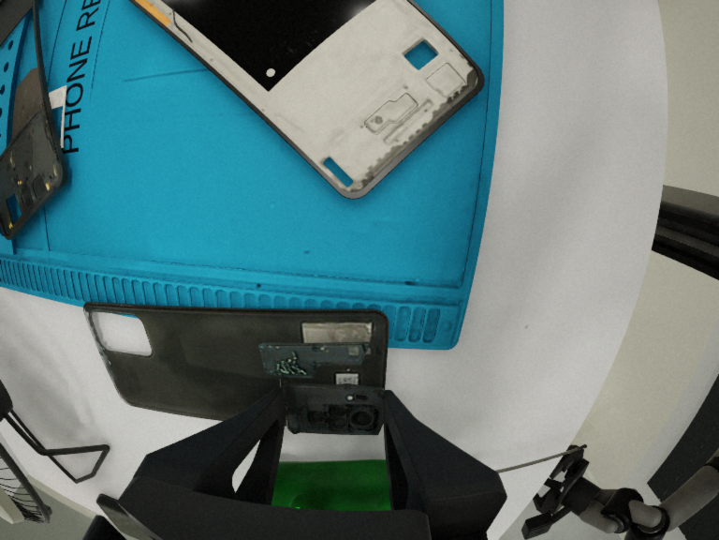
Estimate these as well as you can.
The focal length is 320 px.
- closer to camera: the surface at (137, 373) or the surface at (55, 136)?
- That would be the surface at (55, 136).
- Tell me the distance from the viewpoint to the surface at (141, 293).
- It's roughly 123 mm from the lens.
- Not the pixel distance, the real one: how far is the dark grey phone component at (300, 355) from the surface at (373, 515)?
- 84 mm
